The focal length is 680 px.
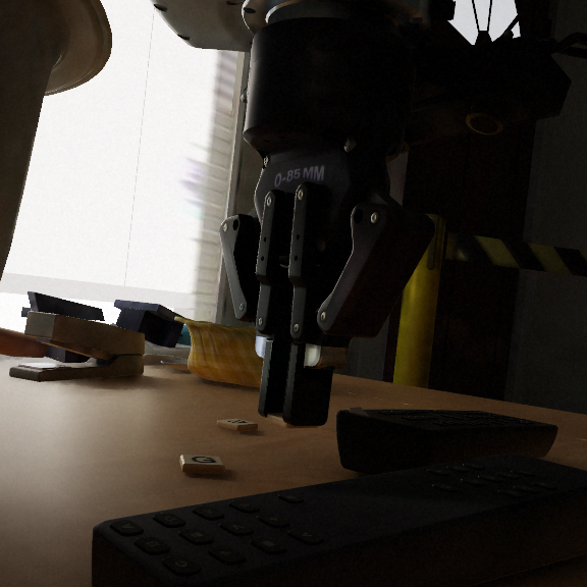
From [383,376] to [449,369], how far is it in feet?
1.212

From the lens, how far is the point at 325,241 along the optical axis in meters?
0.297

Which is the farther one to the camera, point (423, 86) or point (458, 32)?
point (458, 32)

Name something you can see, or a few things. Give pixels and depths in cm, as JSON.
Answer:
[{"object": "stapler", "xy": [49, 329], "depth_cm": 54.7}, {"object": "dark remote", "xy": [313, 566], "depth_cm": 14.3}]

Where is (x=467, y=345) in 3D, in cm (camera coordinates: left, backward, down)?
(-52.2, -204.1, 15.8)

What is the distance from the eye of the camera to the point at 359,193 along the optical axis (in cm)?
28.5

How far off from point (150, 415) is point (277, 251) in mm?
172

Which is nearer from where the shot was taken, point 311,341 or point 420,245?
point 420,245

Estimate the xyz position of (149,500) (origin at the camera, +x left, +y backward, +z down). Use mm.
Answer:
(53, -247, 76)

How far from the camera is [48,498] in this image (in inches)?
9.32

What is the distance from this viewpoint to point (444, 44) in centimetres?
177.0

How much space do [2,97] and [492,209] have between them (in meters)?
2.028

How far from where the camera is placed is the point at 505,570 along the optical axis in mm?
197

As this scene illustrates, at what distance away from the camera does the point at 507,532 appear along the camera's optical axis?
190 mm

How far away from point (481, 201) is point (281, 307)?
1793 mm

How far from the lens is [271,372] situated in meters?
0.319

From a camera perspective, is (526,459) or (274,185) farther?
(274,185)

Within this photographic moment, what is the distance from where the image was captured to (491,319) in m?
2.174
